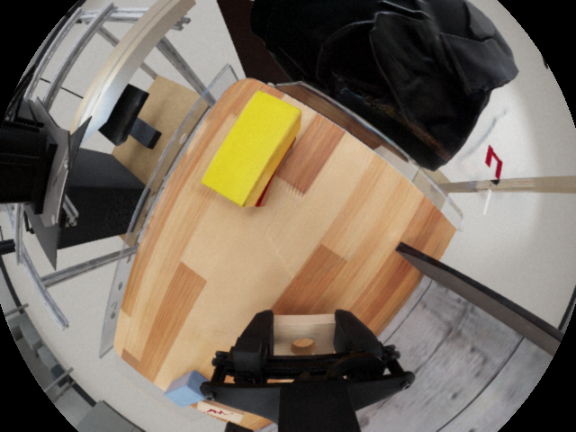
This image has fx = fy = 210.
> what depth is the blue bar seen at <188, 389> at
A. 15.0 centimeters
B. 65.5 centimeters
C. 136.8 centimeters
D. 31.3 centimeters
A.
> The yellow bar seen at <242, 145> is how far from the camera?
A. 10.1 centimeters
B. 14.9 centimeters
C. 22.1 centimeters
A.
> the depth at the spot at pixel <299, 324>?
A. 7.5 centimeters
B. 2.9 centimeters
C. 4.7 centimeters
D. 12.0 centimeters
D.
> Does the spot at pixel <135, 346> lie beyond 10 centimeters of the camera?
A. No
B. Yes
B.
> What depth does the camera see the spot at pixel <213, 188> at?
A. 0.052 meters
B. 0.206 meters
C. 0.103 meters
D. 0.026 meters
C.
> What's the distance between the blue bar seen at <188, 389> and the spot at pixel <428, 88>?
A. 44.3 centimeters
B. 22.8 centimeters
A.
